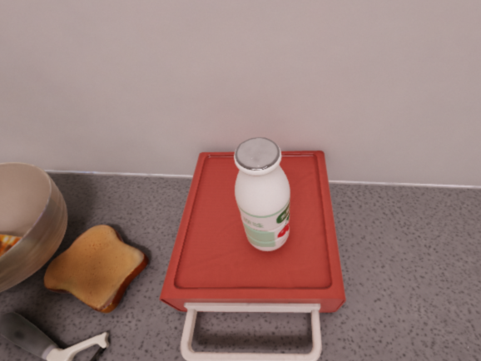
Prompt: Would the white yogurt drink bottle go between two walls 100 millimetres apart? Format: JSON
Response: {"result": true}

Prompt: Pick the nearer of the brown toast slice and the white yogurt drink bottle. Format: JSON
Response: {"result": "white yogurt drink bottle"}

Prompt: Please determine how far apart the brown toast slice at (101, 289) and the white yogurt drink bottle at (252, 184) are. Answer in mm. Format: JSON
Response: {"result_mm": 275}

